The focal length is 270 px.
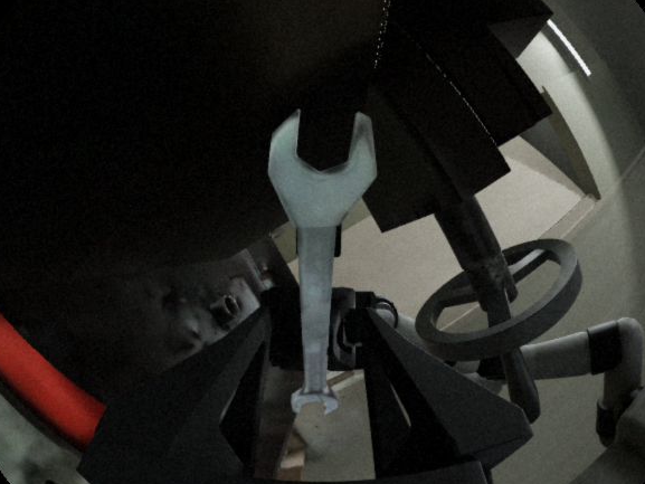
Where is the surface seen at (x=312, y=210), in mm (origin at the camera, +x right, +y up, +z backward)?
(-4, 12, -108)

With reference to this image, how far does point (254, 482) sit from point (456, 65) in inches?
6.45

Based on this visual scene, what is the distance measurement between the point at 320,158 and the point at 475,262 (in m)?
0.131

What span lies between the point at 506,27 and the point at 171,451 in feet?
0.841

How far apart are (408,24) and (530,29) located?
13.8cm

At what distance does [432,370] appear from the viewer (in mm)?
57

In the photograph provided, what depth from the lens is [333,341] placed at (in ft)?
0.462

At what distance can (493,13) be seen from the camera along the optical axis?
0.110m

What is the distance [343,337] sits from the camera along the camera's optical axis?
200mm

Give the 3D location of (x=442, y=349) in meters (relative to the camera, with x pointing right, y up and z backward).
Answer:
(0.074, -0.066, -0.148)

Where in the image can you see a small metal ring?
(221, 309)

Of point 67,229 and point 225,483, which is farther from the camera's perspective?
point 67,229

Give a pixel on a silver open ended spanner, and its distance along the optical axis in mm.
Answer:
(324, 195), 106 mm

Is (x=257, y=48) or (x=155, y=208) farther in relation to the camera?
(x=155, y=208)

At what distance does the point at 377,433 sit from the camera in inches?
2.98

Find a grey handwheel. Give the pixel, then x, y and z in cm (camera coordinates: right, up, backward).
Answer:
(529, 326), at (10.8, -4.4, -10.9)

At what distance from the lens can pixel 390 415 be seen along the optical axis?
0.080 metres

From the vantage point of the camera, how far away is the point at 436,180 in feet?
0.387

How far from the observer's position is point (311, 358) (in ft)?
0.464

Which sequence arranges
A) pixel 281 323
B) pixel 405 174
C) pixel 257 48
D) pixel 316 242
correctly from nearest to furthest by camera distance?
pixel 257 48
pixel 316 242
pixel 405 174
pixel 281 323
